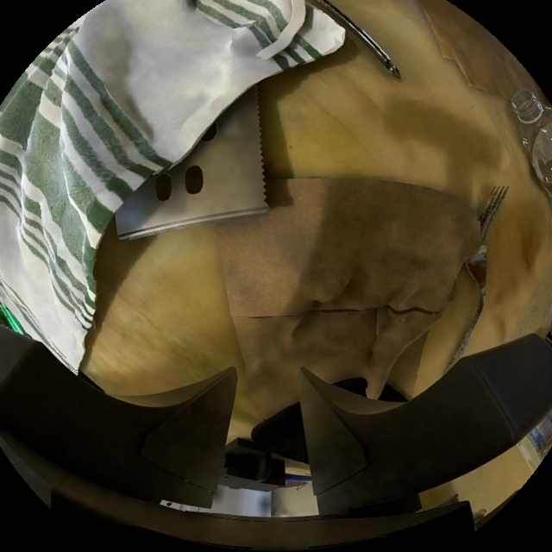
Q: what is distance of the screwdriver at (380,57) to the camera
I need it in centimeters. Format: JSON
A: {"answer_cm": 7.3}
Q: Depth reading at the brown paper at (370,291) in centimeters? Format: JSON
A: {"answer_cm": 13.1}
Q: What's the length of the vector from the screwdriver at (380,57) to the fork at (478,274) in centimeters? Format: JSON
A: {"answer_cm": 16.3}
